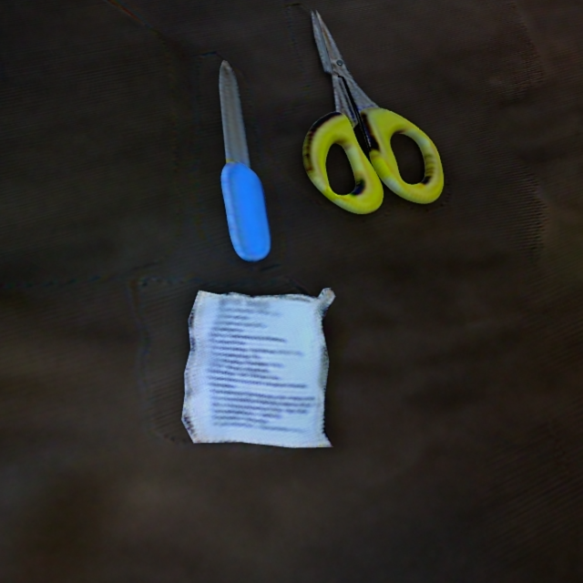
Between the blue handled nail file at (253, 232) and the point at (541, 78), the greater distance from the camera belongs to the point at (541, 78).
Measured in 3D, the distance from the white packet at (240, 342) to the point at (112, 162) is 8.2 centimeters.
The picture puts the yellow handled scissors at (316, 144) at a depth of 17.9 centimeters.
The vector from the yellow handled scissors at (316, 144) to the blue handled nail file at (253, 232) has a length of 4.4 centimeters.
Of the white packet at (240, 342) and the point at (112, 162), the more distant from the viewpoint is the point at (112, 162).
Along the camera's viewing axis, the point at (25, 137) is 17.1 centimeters out.
